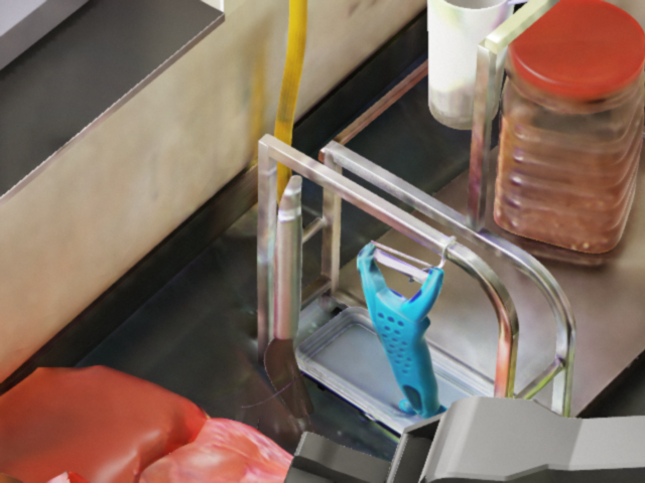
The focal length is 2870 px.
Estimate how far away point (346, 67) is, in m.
2.247
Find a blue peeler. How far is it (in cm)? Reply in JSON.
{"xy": [407, 328], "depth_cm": 187.5}
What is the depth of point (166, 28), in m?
2.027
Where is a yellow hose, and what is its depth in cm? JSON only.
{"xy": [291, 66], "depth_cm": 205.5}
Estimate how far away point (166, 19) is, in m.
2.033
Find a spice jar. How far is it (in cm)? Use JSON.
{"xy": [595, 178], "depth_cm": 210.1}
